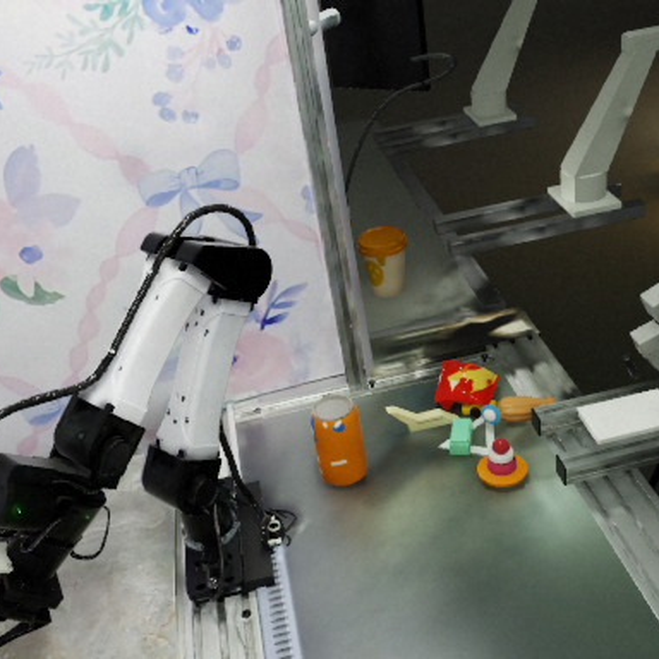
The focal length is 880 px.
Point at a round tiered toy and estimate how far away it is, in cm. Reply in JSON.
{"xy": [503, 462], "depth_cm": 114.2}
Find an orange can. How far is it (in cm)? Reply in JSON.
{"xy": [337, 465], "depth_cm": 117.6}
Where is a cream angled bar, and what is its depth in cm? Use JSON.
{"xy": [426, 417], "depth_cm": 127.4}
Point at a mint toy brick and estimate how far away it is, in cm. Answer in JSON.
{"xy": [460, 438], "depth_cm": 121.4}
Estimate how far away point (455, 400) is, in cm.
129.2
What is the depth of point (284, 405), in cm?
140.2
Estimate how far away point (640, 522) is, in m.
1.07
